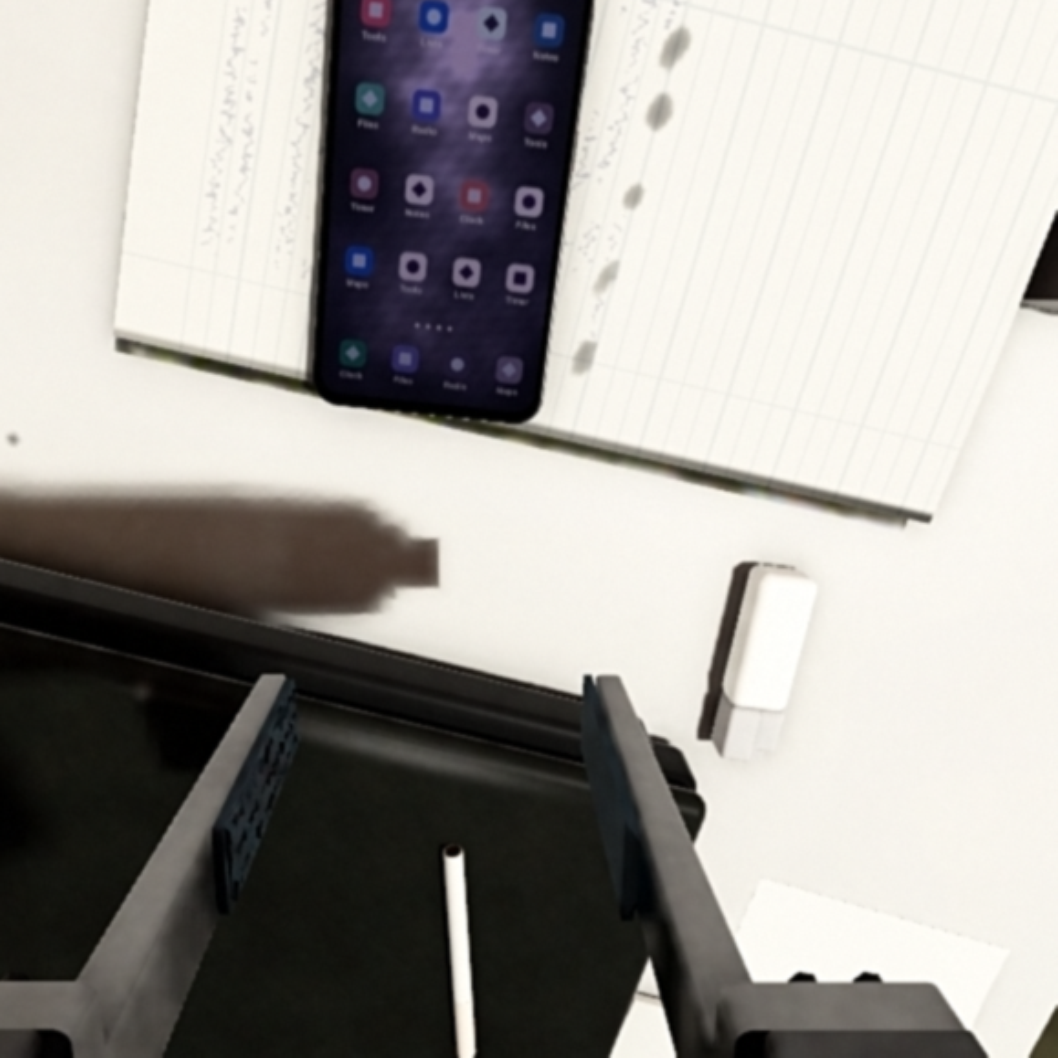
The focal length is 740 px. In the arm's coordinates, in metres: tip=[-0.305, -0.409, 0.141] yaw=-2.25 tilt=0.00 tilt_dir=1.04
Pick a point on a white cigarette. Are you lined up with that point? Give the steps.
White cigarette: pixel (457, 874)
Going straight down, the gripper lands at: (453, 565)
Gap right in the picture ~ 0.003 m
Gap up in the picture ~ -0.094 m
Picture right, in the arm's axes = (cos(yaw), sin(yaw)) = (cos(-2.25), sin(-2.25)) = (-0.628, -0.778)
Picture up, in the arm's axes = (-sin(yaw), cos(yaw)) = (0.778, -0.628)
Move = gap right * picture right + gap up * picture up = 0.003 * (-0.628, -0.778) + (-0.094) * (0.778, -0.628) = (-0.075, 0.057) m
Goal = tip + move = (-0.305, -0.409) + (-0.075, 0.057) = (-0.380, -0.352) m
Distance to move = sqrt((-0.075)**2 + 0.057**2) = 0.094 m
Lined up (within 0.02 m)? 0.094 >= 0.02, so no
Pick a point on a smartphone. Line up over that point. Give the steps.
Smartphone: pixel (410, 50)
Going straight down, the gripper lands at: (453, 565)
Gap right in the picture ~ -0.010 m
Gap up in the picture ~ 0.170 m
Picture right, in the arm's axes = (cos(yaw), sin(yaw)) = (cos(-2.25), sin(-2.25)) = (-0.628, -0.778)
Picture up, in the arm's axes = (-sin(yaw), cos(yaw)) = (0.778, -0.628)
Move = gap right * picture right + gap up * picture up = -0.010 * (-0.628, -0.778) + 0.170 * (0.778, -0.628) = (0.139, -0.099) m
Goal = tip + move = (-0.305, -0.409) + (0.139, -0.099) = (-0.166, -0.508) m
Distance to move = sqrt(0.139**2 + (-0.099)**2) = 0.171 m
Lined up before the move (within 0.02 m)? 0.171 >= 0.02, so no
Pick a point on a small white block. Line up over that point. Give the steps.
Small white block: pixel (768, 653)
Going straight down, the gripper lands at: (453, 565)
Gap right in the picture ~ 0.116 m
Gap up in the picture ~ -0.029 m
Picture right, in the arm's axes = (cos(yaw), sin(yaw)) = (cos(-2.25), sin(-2.25)) = (-0.628, -0.778)
Picture up, in the arm's axes = (-sin(yaw), cos(yaw)) = (0.778, -0.628)
Move = gap right * picture right + gap up * picture up = 0.116 * (-0.628, -0.778) + (-0.029) * (0.778, -0.628) = (-0.095, -0.072) m
Goal = tip + move = (-0.305, -0.409) + (-0.095, -0.072) = (-0.400, -0.481) m
Distance to move = sqrt((-0.095)**2 + (-0.072)**2) = 0.119 m
Lined up before the move (within 0.02 m)? 0.119 >= 0.02, so no
